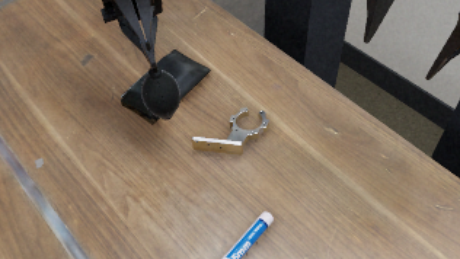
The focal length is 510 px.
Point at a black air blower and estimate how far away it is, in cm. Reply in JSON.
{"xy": [168, 99], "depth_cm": 67.7}
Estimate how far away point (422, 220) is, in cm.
65.7
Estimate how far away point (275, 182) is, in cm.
71.8
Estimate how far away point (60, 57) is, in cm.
93.1
